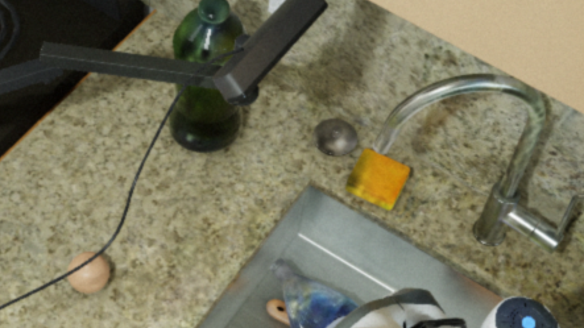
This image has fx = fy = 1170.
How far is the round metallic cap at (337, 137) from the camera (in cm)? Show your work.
Actual size ≈ 6.9 cm
Edges: (312, 137), (356, 137)
Apparent size = 356 - 312 = 44 px
Depth = focal length · actual size / apparent size = 1170 · 6.9 / 44 = 183.5 cm
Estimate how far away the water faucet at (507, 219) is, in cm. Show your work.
Actual size ≈ 7.4 cm
Edges: (484, 207), (532, 232)
Apparent size = √((532 - 484)² + (232 - 207)²) = 54 px
Depth = focal length · actual size / apparent size = 1170 · 7.4 / 54 = 160.3 cm
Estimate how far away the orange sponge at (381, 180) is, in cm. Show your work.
Actual size ≈ 7.8 cm
Edges: (353, 167), (401, 190)
Apparent size = √((401 - 353)² + (190 - 167)²) = 53 px
Depth = focal length · actual size / apparent size = 1170 · 7.8 / 53 = 172.2 cm
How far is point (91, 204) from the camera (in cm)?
168.3
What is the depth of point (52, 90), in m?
1.798
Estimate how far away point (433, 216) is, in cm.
173.0
